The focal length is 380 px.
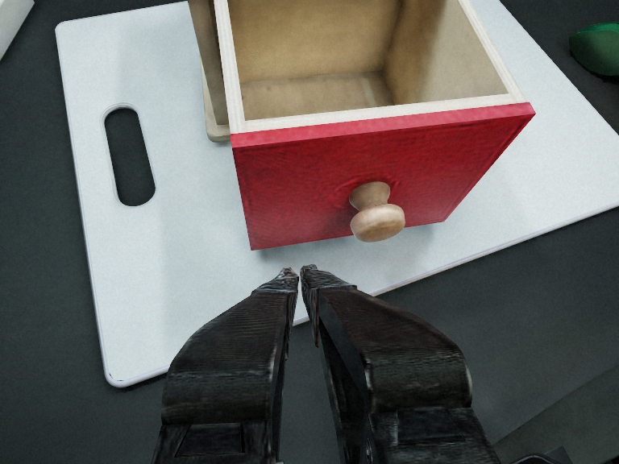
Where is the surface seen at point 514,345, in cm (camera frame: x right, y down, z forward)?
(11.3, 6.3, 20.8)

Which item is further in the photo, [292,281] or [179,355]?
[292,281]

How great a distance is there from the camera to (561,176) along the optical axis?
255mm

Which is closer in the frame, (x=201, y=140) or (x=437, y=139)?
(x=437, y=139)

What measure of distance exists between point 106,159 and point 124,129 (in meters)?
0.029

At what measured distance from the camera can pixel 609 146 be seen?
269mm

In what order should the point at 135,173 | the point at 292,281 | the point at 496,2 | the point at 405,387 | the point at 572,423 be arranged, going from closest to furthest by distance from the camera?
the point at 405,387, the point at 292,281, the point at 572,423, the point at 135,173, the point at 496,2

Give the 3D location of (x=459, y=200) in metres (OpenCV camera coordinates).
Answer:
(0.079, -0.016, 0.200)

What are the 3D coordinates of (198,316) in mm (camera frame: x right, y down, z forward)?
(-58, 45, 199)

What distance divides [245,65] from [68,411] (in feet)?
0.709

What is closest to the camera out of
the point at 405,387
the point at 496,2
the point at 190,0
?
the point at 405,387

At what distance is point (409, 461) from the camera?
0.206 ft

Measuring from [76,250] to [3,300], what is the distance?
42mm

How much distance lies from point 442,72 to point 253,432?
0.614 feet

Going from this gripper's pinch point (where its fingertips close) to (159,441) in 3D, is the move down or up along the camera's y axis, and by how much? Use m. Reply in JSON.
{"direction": "down", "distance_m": 0.020}

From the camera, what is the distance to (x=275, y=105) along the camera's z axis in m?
0.249

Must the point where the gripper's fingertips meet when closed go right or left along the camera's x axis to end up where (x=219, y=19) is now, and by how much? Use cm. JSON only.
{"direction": "left", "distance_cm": 3.2}

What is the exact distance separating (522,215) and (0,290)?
306mm

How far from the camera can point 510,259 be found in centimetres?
23.0

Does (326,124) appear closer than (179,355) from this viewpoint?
No

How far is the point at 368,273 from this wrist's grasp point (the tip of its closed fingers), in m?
0.077

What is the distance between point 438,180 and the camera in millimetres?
175

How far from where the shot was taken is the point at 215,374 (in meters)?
0.070

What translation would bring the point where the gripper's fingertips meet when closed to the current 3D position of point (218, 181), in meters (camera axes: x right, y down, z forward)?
(-0.052, -0.047, 0.086)

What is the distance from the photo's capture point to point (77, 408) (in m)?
0.182

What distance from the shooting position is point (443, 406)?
7.2cm

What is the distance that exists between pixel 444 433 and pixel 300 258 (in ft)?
0.505
